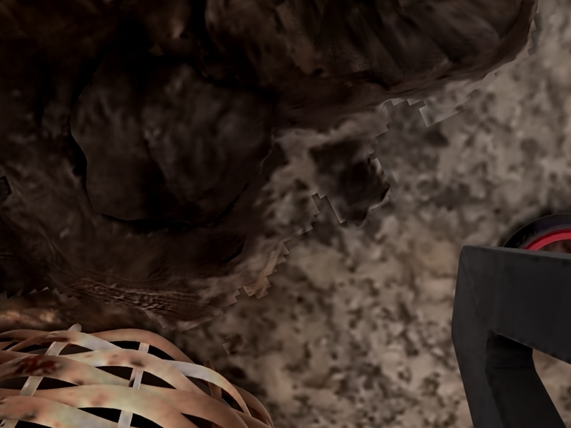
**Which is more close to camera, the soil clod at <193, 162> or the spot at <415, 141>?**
the soil clod at <193, 162>

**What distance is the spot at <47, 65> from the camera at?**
0.188 metres

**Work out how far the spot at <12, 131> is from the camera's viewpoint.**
0.192 metres

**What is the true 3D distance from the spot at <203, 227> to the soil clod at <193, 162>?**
0.029 metres

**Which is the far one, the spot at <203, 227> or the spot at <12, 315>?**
the spot at <12, 315>

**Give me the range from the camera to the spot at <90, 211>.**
0.200 metres

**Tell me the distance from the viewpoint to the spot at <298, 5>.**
0.177 metres

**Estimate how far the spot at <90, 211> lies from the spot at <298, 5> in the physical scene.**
0.080 metres

